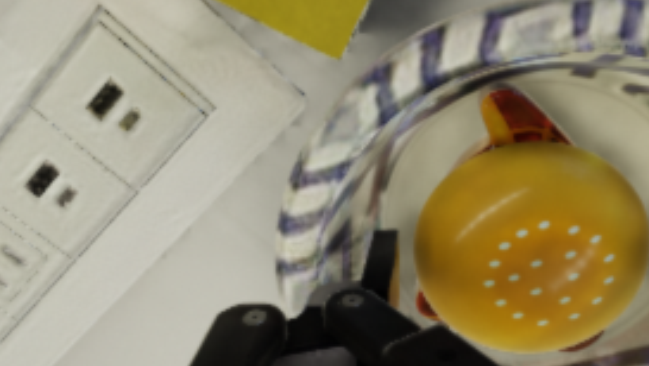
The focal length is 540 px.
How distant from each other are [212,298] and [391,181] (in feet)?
0.272

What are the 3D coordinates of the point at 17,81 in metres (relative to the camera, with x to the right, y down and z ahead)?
(-0.092, -0.032, 0.185)

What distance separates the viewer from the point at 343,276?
0.530ft

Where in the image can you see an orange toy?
(555, 274)

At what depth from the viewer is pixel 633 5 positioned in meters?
0.109

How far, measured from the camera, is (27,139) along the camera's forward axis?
0.633ft

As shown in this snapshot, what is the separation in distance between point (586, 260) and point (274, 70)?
10.6cm

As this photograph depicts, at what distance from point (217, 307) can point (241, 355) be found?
11.4 centimetres

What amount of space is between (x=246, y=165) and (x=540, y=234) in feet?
0.312

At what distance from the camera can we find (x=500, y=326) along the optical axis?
6.10 inches

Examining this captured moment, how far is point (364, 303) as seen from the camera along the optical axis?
0.111 meters

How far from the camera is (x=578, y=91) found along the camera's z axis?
150 mm

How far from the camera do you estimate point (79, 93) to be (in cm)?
18.3

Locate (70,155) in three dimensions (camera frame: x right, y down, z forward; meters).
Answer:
(-0.080, -0.009, 0.193)

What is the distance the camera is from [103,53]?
17.6 cm
